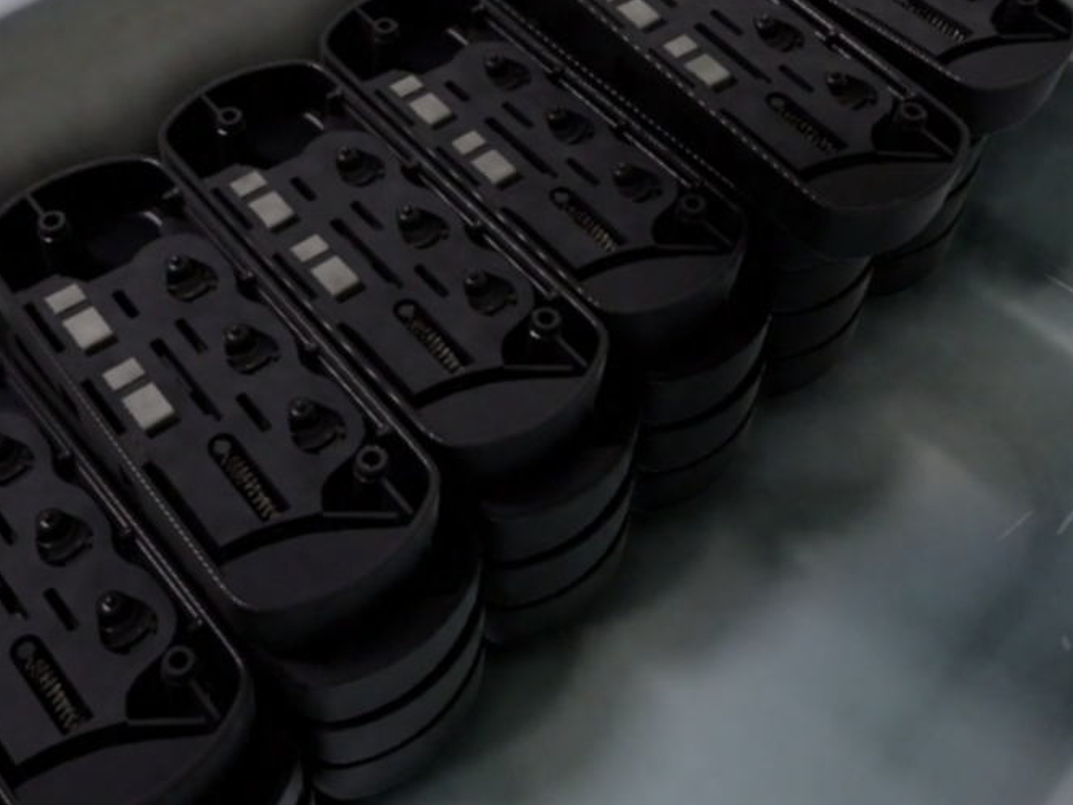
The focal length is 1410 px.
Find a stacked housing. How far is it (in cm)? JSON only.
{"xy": [275, 396], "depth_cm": 19.5}
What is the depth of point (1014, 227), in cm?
28.5
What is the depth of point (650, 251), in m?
0.219
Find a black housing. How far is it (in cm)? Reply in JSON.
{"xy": [624, 10], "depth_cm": 23.6}
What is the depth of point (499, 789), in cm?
20.9
